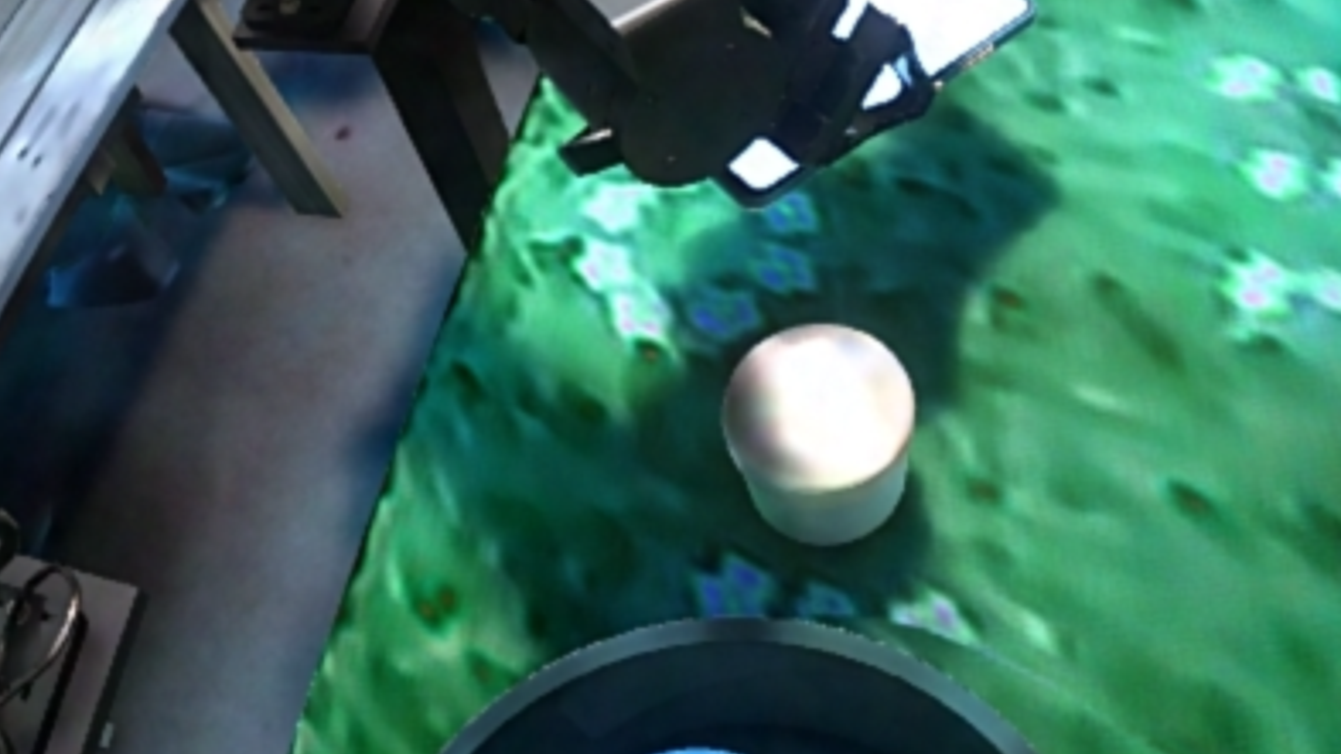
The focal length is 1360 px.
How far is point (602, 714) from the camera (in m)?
0.500
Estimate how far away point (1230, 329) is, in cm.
59.6
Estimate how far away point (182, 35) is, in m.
1.216
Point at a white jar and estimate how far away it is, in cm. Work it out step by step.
Location: (786, 397)
Edges: (818, 324), (818, 545)
Apparent span = 545 − 324 = 221 px
Actual span ≈ 9.3 cm
Depth = focal length × actual span ÷ apparent span = 1360 × 9.3 ÷ 221 = 57.2 cm
